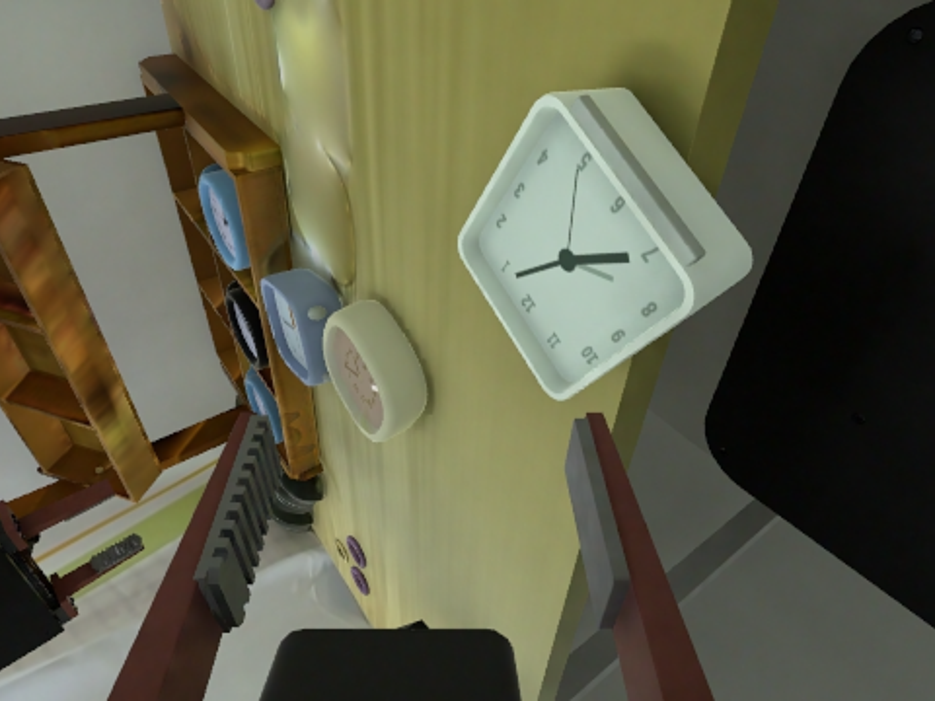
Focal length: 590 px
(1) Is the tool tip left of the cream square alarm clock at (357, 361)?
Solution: nope
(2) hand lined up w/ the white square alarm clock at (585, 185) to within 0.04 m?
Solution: nope
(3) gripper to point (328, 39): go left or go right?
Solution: left
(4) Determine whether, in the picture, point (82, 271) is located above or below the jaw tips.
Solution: above
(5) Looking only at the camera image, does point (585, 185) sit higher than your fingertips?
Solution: yep
